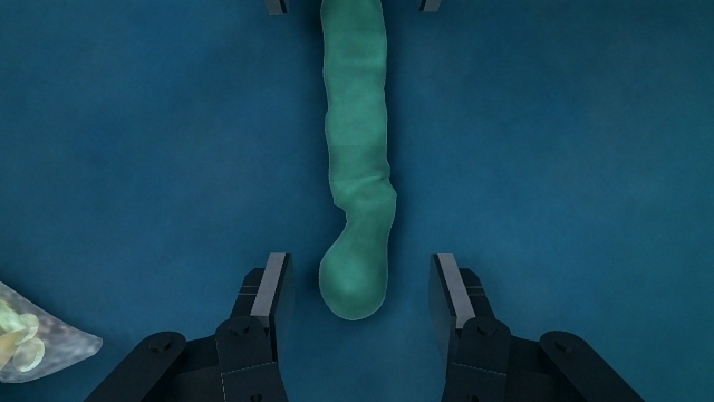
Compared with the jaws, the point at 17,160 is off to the left.
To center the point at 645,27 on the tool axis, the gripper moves 11.2 cm to the right and 7.5 cm up.
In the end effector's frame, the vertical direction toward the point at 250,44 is up.
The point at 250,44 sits 20.5 cm from the camera.
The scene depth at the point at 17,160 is 20.2 cm.
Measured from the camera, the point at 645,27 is 20.9 cm away.
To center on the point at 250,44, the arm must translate left.
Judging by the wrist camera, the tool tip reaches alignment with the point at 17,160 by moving up.
